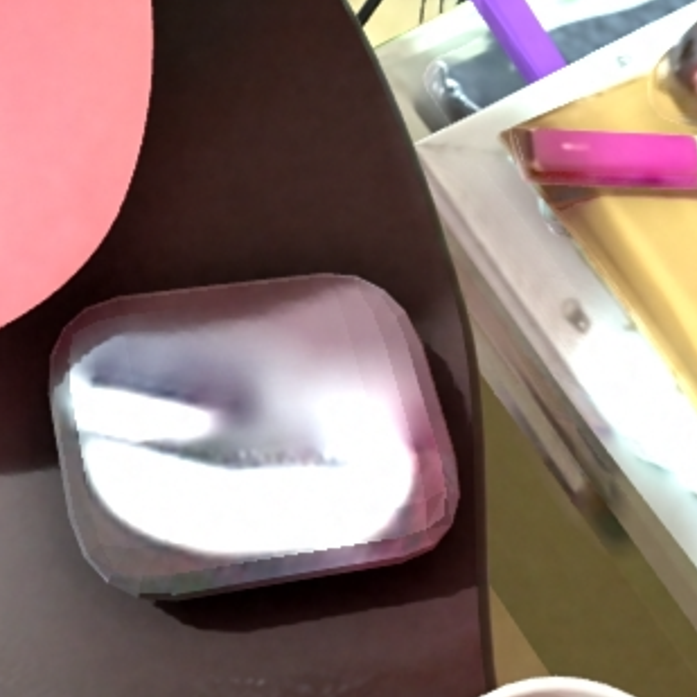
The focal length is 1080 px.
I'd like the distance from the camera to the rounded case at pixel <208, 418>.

16.6 cm.

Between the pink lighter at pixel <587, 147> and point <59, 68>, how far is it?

45.7 cm.

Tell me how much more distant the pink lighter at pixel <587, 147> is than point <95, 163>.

41.3 cm.

